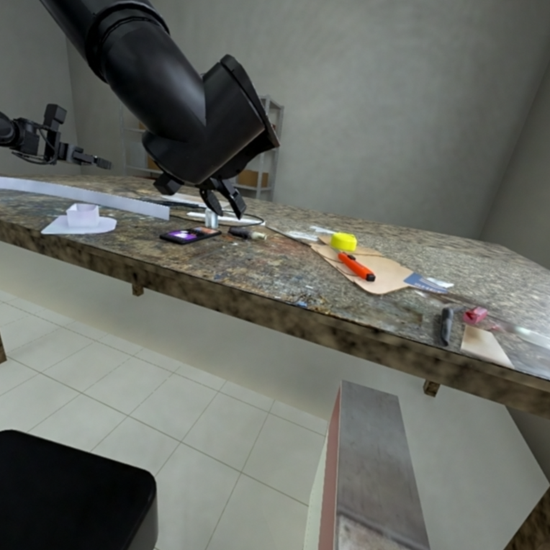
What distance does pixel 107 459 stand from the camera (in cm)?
83.1

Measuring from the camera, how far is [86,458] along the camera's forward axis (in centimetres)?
82.7

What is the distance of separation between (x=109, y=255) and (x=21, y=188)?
0.78m

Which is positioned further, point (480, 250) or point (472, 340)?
point (480, 250)

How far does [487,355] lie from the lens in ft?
1.24

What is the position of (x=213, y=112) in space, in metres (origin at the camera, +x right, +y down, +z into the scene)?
(-0.060, -0.163, 0.243)

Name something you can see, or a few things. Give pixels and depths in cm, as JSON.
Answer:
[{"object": "black smartphone", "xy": [186, 234], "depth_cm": 71.4}, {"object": "long white strip", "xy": [132, 206], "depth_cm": 90.6}, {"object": "brown cutouts", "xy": [398, 274], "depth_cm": 64.3}, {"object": "flat cream offcut", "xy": [471, 345], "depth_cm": 40.0}]

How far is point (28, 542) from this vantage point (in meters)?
0.66

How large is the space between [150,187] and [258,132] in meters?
1.51

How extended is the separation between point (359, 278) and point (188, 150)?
44.8cm

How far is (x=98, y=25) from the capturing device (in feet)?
0.68

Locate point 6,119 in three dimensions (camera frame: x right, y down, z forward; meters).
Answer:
(-0.666, -0.398, 0.637)

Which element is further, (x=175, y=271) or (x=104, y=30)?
(x=175, y=271)

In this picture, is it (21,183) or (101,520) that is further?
(21,183)

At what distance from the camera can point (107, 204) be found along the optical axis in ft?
3.07

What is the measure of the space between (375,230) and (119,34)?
119.2 centimetres

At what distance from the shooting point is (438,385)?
1.59 metres

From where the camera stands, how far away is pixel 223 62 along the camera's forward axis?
0.779 ft
